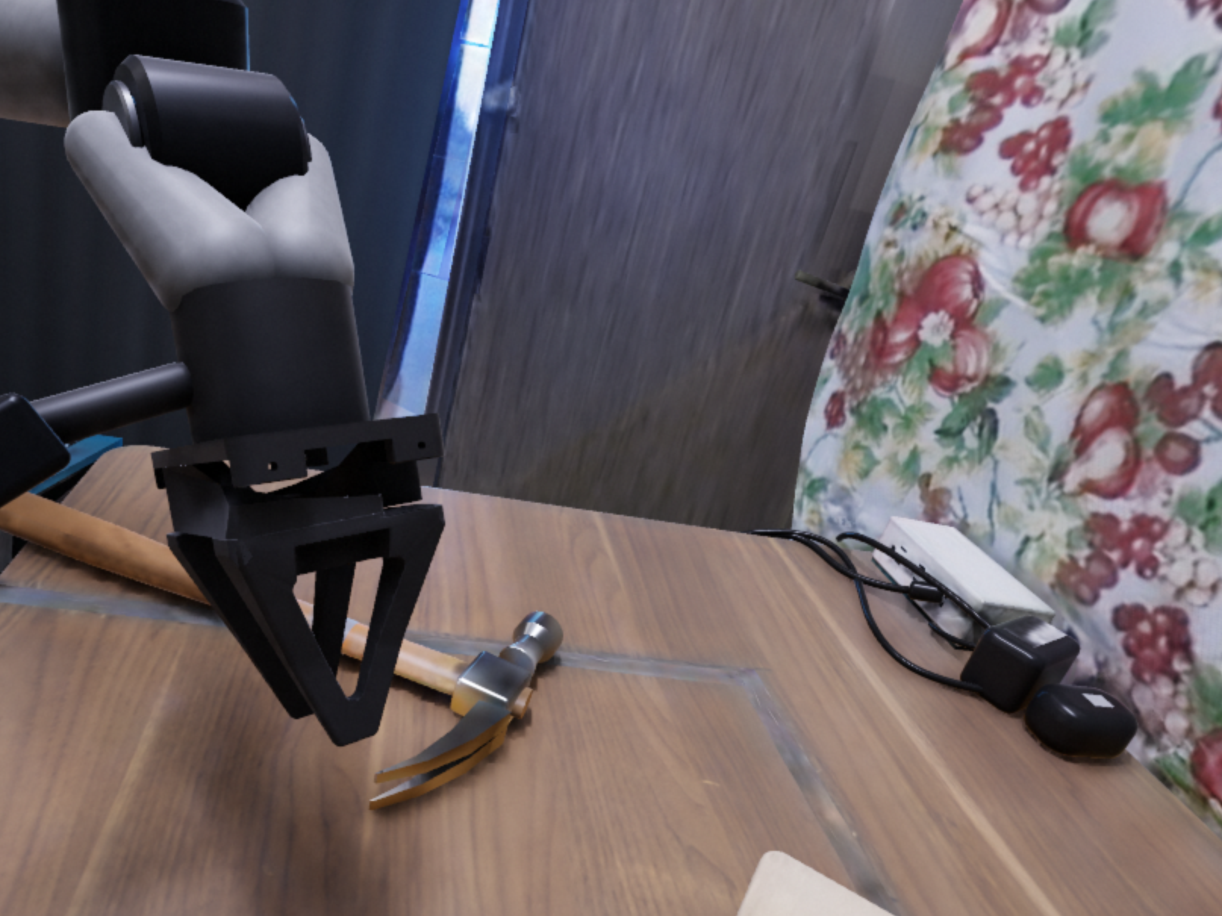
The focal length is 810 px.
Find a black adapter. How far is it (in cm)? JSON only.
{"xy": [1068, 706], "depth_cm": 53.2}
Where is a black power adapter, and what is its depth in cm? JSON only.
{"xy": [1031, 654], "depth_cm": 55.3}
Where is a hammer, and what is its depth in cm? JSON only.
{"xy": [508, 695], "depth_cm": 43.1}
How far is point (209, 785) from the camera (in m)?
0.368
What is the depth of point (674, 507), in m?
2.108
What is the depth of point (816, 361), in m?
1.964
